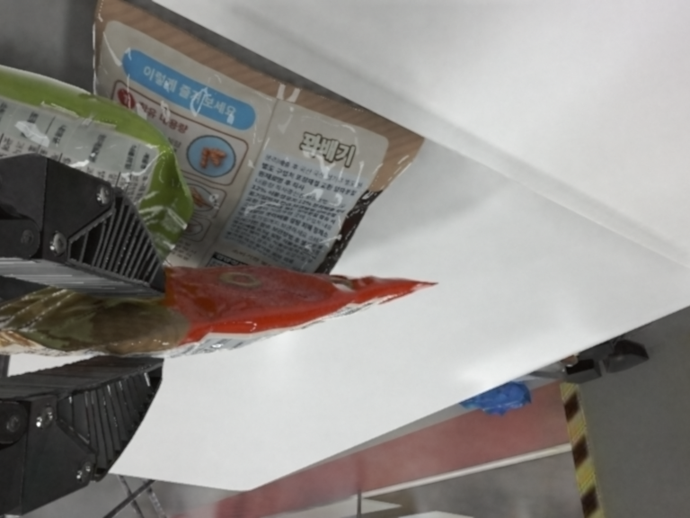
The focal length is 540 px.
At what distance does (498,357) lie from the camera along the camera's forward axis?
0.539 meters

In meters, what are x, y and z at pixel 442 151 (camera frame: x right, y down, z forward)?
(0.055, -0.061, 0.308)

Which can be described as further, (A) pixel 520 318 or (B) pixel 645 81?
(A) pixel 520 318

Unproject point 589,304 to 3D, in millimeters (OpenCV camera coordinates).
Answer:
(198, 37, 446)

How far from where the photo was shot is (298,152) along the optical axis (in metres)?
0.275

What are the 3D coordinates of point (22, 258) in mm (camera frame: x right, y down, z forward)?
(-72, 0, 118)

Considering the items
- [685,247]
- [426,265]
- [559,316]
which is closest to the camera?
[685,247]

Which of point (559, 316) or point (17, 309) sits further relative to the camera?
point (559, 316)

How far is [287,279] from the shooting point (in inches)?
10.00

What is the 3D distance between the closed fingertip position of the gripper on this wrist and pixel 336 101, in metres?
0.153

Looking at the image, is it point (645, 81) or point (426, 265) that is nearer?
point (645, 81)

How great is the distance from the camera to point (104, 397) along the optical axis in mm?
147

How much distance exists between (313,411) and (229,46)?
539mm

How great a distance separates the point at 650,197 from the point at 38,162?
266 mm

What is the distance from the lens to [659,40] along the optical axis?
0.655 ft

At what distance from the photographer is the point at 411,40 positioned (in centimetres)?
20.2

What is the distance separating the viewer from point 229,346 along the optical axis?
0.685 ft

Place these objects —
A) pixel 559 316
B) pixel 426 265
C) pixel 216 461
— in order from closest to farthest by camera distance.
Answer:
pixel 426 265 → pixel 559 316 → pixel 216 461

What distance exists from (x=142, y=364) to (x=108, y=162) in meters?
0.079

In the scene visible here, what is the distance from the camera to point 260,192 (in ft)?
0.930

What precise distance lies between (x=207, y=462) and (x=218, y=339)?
2.844 feet

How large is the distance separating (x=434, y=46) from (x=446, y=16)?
0.012 m

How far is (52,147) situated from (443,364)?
17.50 inches

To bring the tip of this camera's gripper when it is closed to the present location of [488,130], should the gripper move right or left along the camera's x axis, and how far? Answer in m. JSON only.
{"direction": "right", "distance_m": 0.139}

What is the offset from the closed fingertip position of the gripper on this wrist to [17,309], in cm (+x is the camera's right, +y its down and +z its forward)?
(-5.4, -0.4, 2.3)

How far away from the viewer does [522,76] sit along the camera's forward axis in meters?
0.214

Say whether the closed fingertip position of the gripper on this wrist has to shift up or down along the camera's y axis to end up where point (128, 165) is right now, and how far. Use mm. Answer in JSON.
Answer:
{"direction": "up", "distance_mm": 60}
